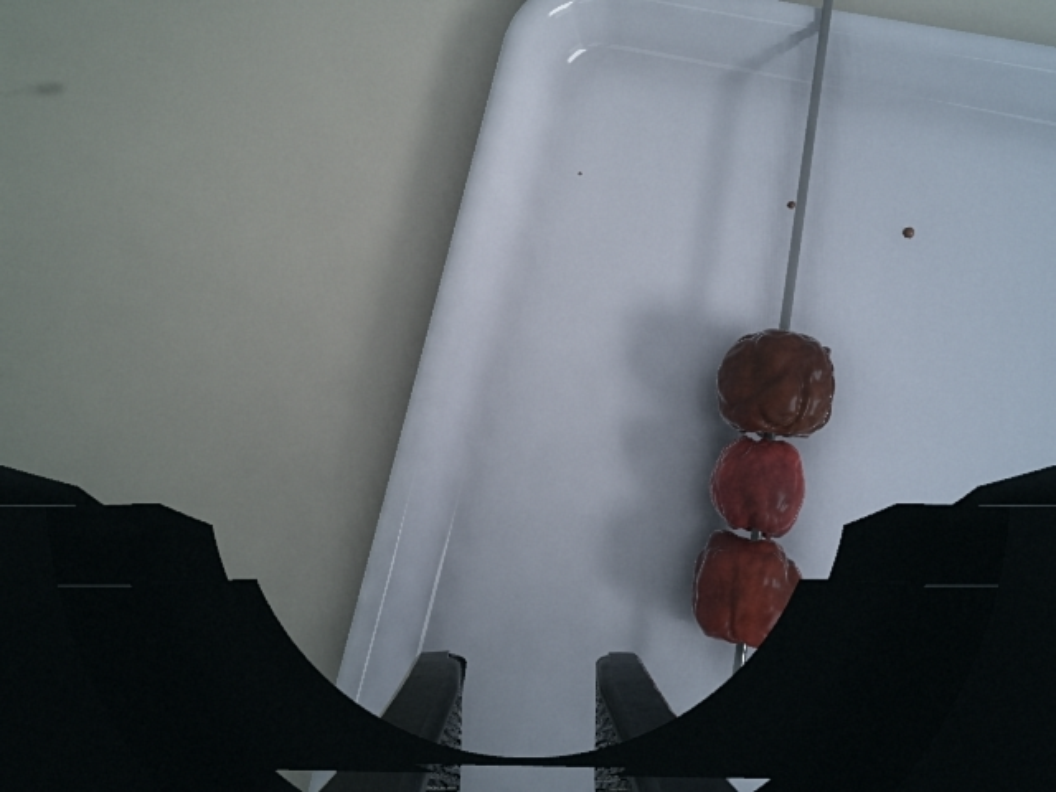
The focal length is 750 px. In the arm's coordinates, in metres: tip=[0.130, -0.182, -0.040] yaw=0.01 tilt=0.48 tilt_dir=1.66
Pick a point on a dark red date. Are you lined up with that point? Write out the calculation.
Dark red date: at (774, 375)
Spot straight below the gripper: (538, 649)
Error right in the picture: about 0.056 m
Error up in the picture: about 0.064 m
Picture right, in the arm's axes = (cos(yaw), sin(yaw)) = (cos(0.01), sin(0.01)) = (1.000, 0.010)
Picture up, in the arm's axes = (-sin(yaw), cos(yaw)) = (-0.010, 1.000)
Move = error right * picture right + error up * picture up = 0.056 * (1.000, 0.010) + 0.064 * (-0.010, 1.000) = (0.055, 0.065) m
Target = tip + move = (0.130, -0.182) + (0.055, 0.065) = (0.185, -0.117) m
Distance to move = sqrt(0.055^2 + 0.065^2) = 0.085 m
Lined up (within 0.02 m)? 0.085 >= 0.02, so no
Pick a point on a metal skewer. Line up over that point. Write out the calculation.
Metal skewer: at (820, 61)
Spot straight below the gripper: (538, 649)
Error right in the picture: about 0.075 m
Error up in the picture: about 0.151 m
Picture right, in the arm's axes = (cos(yaw), sin(yaw)) = (cos(0.01), sin(0.01)) = (1.000, 0.010)
Picture up, in the arm's axes = (-sin(yaw), cos(yaw)) = (-0.010, 1.000)
Move = error right * picture right + error up * picture up = 0.075 * (1.000, 0.010) + 0.151 * (-0.010, 1.000) = (0.073, 0.152) m
Target = tip + move = (0.130, -0.182) + (0.073, 0.152) = (0.203, -0.030) m
Distance to move = sqrt(0.073^2 + 0.152^2) = 0.169 m
Lined up to begin with (within 0.02 m)? 0.169 >= 0.02, so no
